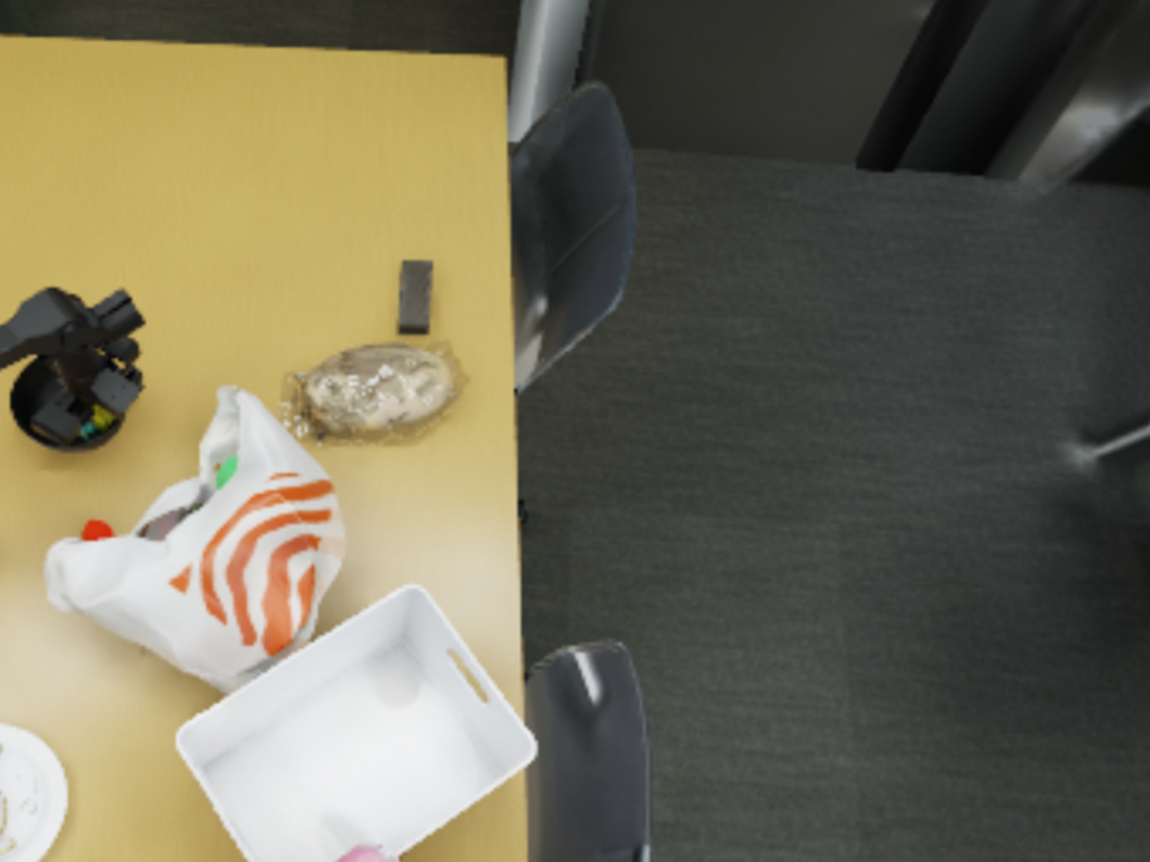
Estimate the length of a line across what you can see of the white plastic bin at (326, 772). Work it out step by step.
Real span ≈ 41.1 cm
Edge pixels: (227, 831), (483, 666)
Span in pixels = sqrt((483 - 227)^2 + (831 - 666)^2) = 305 px
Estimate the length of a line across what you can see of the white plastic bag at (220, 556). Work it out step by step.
Real span ≈ 35.9 cm
Edge pixels: (131, 642), (317, 463)
Span in pixels = sqrt((317 - 131)^2 + (642 - 463)^2) = 258 px
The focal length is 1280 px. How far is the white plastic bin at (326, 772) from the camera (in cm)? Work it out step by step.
Depth = focal length * real span / span in pixels = 1280 * 41.1 / 305 = 172.5 cm
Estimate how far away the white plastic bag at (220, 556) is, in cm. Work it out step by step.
Depth = focal length * real span / span in pixels = 1280 * 35.9 / 258 = 178.1 cm
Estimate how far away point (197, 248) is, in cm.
207.3
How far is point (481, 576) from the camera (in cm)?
187.8
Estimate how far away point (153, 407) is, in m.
1.957
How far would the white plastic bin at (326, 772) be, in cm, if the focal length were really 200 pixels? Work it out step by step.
Depth = focal length * real span / span in pixels = 200 * 41.1 / 305 = 27.0 cm
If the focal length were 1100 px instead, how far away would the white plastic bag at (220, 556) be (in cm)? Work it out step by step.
Depth = focal length * real span / span in pixels = 1100 * 35.9 / 258 = 153.1 cm
